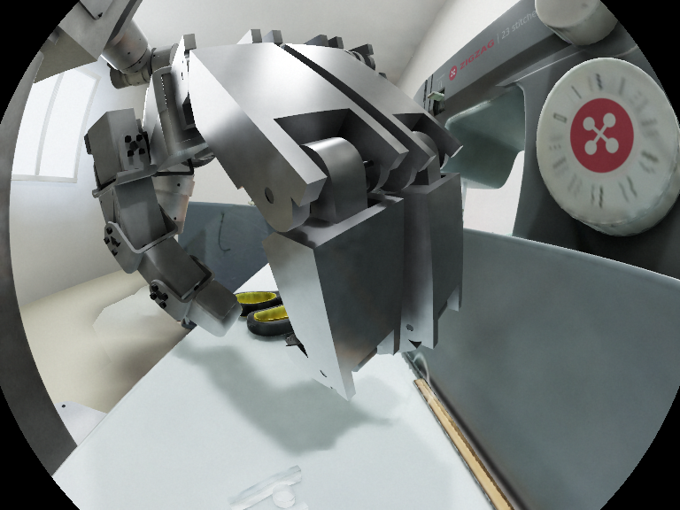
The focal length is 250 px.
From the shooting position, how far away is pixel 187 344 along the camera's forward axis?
142 millimetres

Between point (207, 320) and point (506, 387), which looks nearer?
point (506, 387)

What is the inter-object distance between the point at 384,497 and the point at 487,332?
0.263 ft

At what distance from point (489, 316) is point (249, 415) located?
11.9 centimetres

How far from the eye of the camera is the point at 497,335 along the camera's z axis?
87 millimetres

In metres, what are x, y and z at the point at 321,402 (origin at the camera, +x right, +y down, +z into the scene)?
(-0.009, 0.077, 0.115)

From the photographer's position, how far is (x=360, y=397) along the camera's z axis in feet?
0.402

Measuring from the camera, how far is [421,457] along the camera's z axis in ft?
0.262

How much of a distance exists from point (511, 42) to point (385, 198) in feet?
0.661

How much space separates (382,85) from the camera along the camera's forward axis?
0.061 metres

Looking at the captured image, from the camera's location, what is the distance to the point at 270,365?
142mm

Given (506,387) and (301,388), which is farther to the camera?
(301,388)

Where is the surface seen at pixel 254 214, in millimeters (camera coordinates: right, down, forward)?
(-501, -236, 1402)

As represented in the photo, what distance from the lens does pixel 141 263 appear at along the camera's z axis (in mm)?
104

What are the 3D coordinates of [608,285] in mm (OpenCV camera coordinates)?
(78, 9, 42)

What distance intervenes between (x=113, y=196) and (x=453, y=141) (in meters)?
0.148

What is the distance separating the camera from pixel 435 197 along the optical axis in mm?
56

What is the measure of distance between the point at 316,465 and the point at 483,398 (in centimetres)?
7.5

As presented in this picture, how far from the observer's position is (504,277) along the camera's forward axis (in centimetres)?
9.0

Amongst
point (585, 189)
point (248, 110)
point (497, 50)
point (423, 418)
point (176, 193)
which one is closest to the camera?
point (248, 110)

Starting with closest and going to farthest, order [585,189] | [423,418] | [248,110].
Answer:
1. [248,110]
2. [585,189]
3. [423,418]

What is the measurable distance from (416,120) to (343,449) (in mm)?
125

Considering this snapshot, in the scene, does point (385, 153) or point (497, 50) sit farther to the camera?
point (497, 50)
